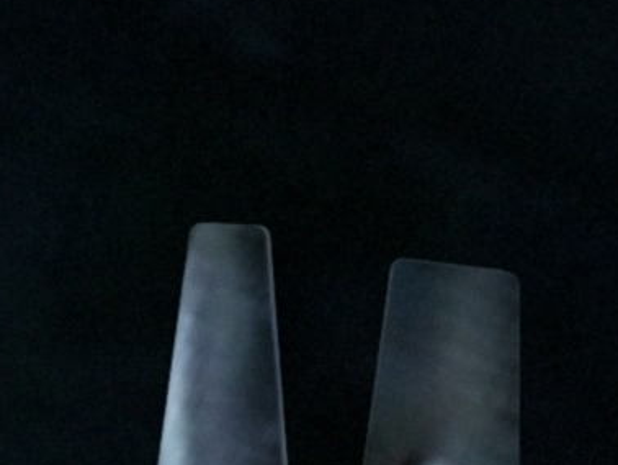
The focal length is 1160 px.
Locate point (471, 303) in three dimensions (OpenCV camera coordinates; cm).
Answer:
(1.3, 0.6, 9.0)

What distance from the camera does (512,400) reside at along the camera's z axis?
9.0 centimetres

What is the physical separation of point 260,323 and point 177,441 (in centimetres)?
1.1

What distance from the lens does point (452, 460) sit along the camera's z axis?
0.295ft

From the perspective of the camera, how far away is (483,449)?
0.294 feet

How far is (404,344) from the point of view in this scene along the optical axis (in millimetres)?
90

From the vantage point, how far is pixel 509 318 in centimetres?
9.0

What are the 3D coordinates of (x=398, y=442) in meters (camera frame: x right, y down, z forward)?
(0.007, 0.016, 0.090)

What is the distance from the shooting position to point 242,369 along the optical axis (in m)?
0.090

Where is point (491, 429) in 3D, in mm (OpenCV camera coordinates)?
(14, 15, 90)

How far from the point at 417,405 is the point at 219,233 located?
2.0 centimetres

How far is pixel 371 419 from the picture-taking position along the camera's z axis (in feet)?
0.299

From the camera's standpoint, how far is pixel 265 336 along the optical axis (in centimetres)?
9.0

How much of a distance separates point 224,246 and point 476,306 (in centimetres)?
2.0

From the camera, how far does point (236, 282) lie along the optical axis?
9.0 cm
